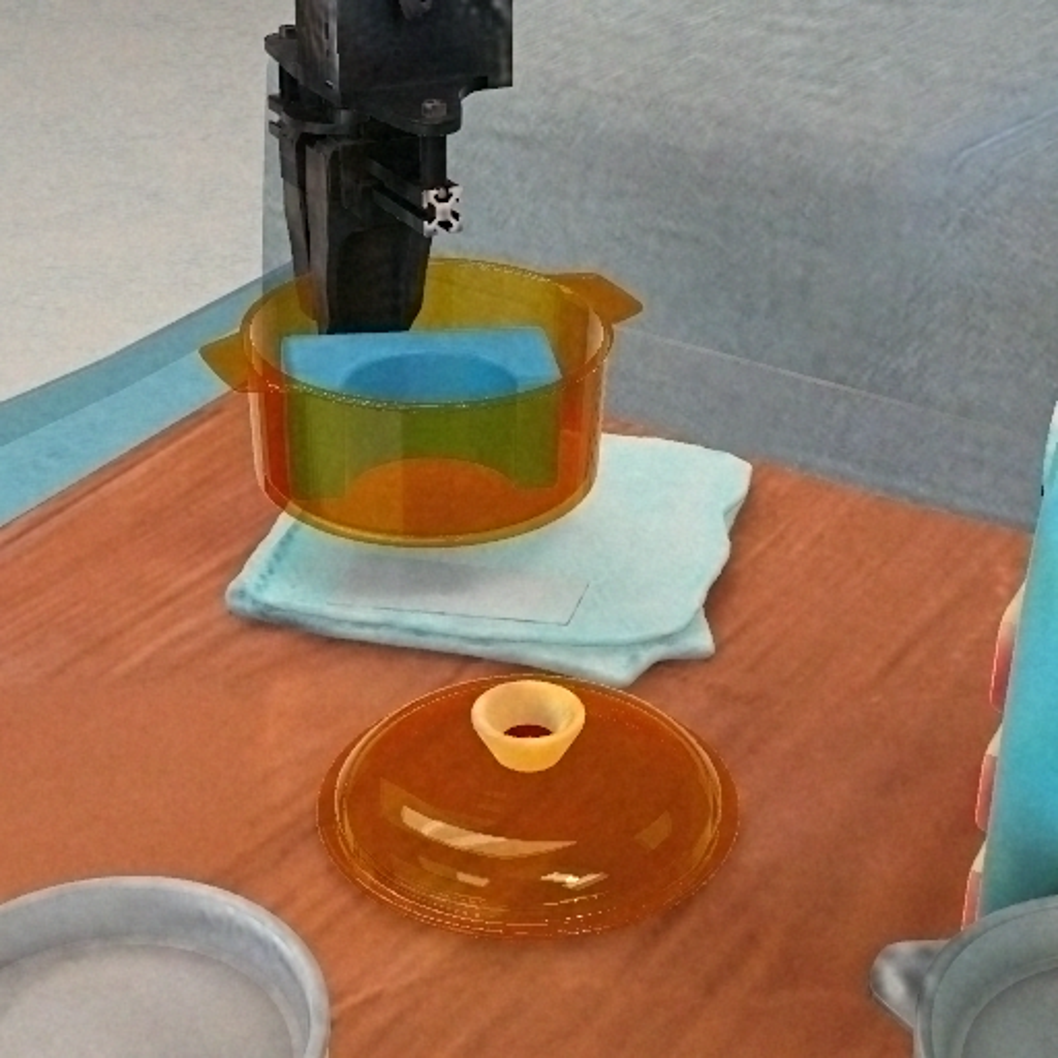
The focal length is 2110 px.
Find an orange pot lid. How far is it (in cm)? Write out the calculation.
Location: (468, 850)
Opposite edges: (316, 807), (739, 807)
Size in the image = 739 − 316 = 423 px
Actual size ≈ 8.8 cm
Distance = focal length × actual size ÷ size in the image = 2110 × 8.8 ÷ 423 = 43.9 cm
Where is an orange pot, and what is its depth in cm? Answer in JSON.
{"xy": [463, 449], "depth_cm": 47.1}
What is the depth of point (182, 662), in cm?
49.6
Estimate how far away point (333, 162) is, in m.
0.50
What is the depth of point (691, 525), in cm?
53.8
